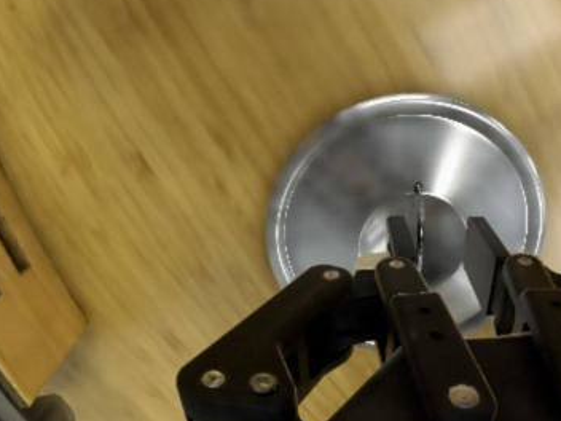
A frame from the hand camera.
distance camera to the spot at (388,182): 17.2 centimetres
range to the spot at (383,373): 8.7 centimetres
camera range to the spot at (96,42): 17.3 centimetres
